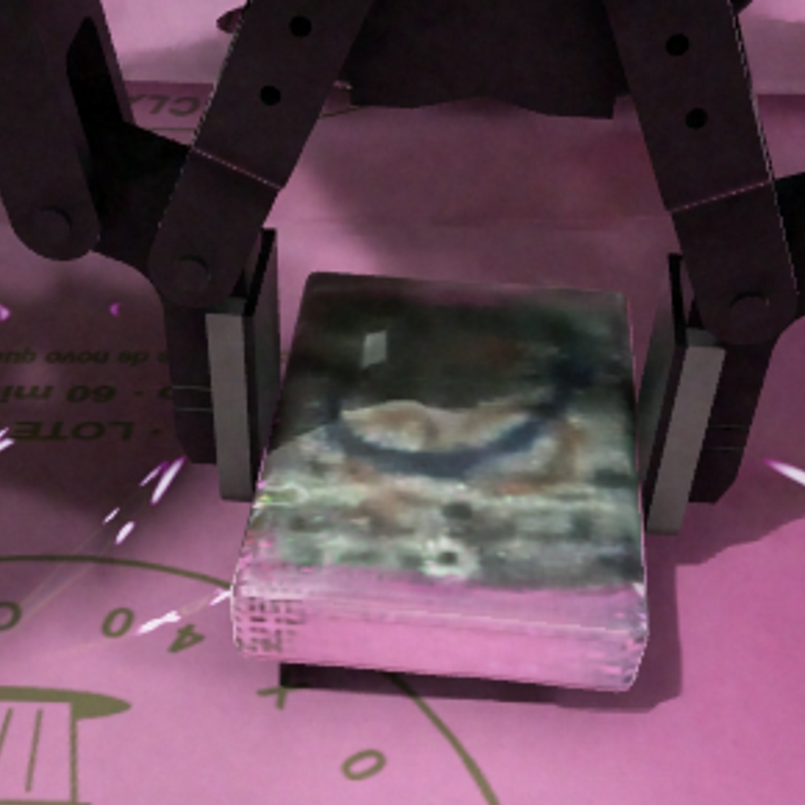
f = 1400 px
- need width of the patterned block
Reply in plain English.
- To grasp the patterned block, the gripper must open about 5.5 centimetres.
- Distance of the patterned block from the lens? Reply in plain English.
- The z-distance from the camera to the patterned block is 19.8 centimetres.
